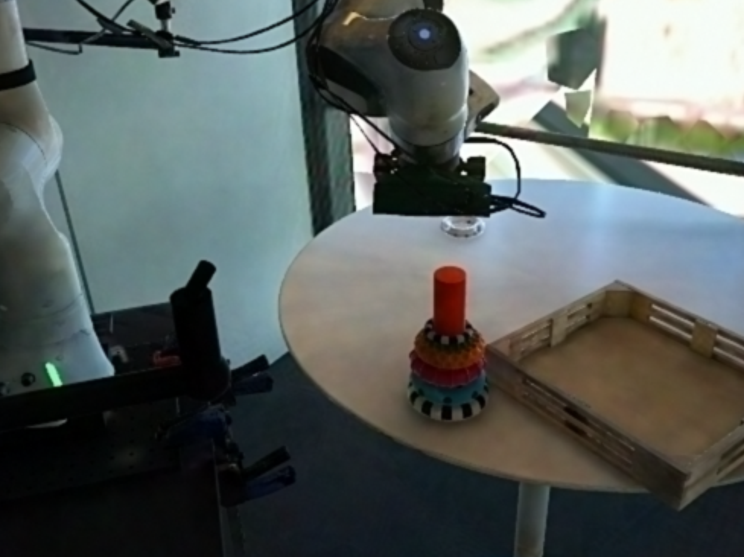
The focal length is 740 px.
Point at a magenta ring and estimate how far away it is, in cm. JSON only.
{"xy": [428, 372], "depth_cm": 92.2}
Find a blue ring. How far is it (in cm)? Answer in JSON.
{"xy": [469, 394], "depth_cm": 92.7}
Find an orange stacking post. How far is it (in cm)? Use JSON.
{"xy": [446, 308], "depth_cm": 89.5}
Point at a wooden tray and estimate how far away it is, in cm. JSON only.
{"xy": [688, 443], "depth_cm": 88.2}
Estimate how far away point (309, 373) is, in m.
1.053
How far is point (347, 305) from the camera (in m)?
1.208
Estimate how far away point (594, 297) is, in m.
1.091
